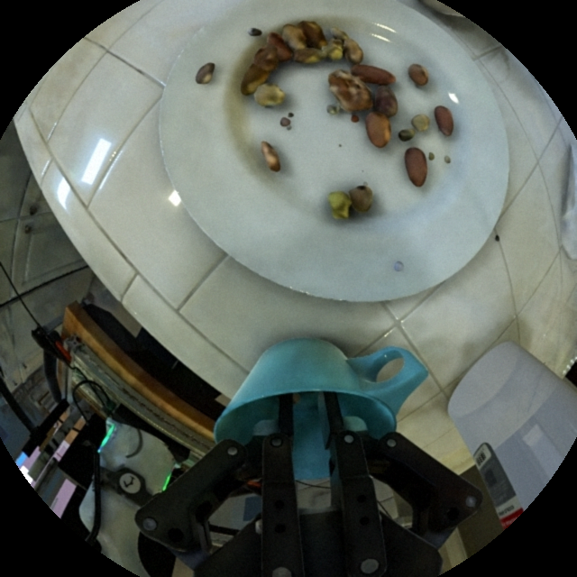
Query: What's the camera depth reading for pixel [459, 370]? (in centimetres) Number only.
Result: 16.0
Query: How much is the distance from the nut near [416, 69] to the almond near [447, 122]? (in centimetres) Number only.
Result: 3.7
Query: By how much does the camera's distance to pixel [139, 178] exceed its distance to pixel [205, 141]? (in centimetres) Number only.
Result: 2.2
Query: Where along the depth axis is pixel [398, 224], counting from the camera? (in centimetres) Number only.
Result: 10.7
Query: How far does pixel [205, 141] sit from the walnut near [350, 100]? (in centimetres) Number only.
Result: 7.5
